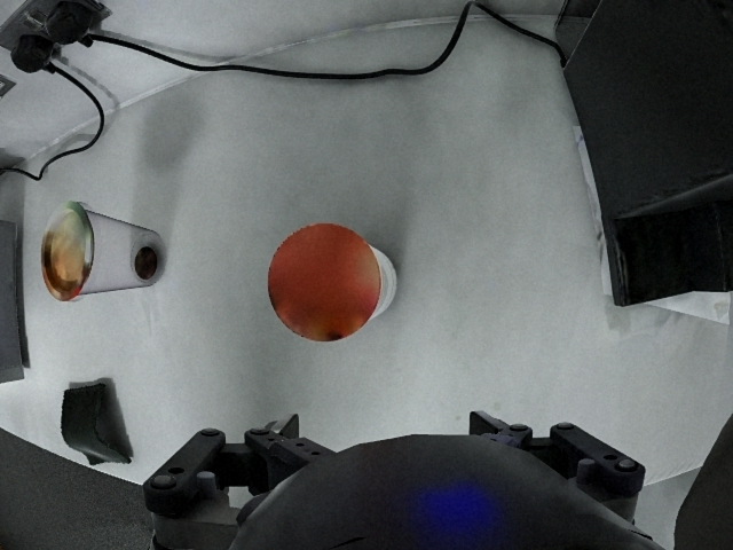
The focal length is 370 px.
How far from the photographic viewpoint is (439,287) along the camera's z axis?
1.156 feet

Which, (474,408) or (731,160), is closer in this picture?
(731,160)

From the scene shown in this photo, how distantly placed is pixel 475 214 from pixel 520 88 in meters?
0.155

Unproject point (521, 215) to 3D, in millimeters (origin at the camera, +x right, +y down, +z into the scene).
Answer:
(154, -58, 339)

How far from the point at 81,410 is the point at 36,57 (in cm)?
47.0

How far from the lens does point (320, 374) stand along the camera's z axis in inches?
14.60

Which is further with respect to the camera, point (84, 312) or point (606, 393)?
point (84, 312)

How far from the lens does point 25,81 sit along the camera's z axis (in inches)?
11.45

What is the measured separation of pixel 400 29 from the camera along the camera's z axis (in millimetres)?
364

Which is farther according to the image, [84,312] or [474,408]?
[84,312]

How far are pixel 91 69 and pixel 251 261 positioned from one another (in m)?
0.346

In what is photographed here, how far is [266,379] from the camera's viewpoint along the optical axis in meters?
0.381

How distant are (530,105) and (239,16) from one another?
332mm

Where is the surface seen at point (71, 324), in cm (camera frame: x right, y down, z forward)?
(-46.1, 7.8, 44.3)

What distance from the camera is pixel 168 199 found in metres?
0.410

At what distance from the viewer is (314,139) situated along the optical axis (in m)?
0.378

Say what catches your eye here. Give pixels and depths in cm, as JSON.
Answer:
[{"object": "black curved sheet", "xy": [83, 401], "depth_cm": 41.0}, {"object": "clear plastic container", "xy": [121, 249], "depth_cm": 32.2}, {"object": "container lid", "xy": [305, 282], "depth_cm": 23.5}]

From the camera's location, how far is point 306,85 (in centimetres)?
38.1
